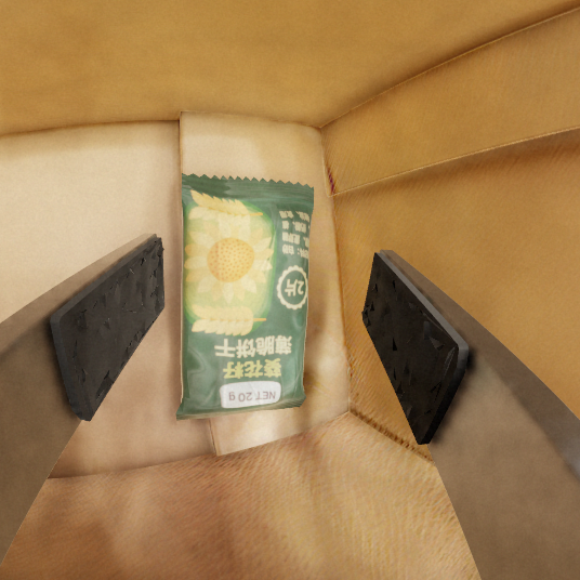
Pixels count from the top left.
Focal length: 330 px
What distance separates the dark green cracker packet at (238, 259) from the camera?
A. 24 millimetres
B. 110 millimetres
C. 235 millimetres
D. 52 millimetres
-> B
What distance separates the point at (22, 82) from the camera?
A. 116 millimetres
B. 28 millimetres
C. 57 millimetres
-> C
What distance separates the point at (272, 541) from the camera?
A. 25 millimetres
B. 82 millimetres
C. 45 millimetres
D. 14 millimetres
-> B
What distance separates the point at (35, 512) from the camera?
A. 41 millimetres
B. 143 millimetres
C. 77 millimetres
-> C
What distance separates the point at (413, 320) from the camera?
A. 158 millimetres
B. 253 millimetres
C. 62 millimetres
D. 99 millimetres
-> C
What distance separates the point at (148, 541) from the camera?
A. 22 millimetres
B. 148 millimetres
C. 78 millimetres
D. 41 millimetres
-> C
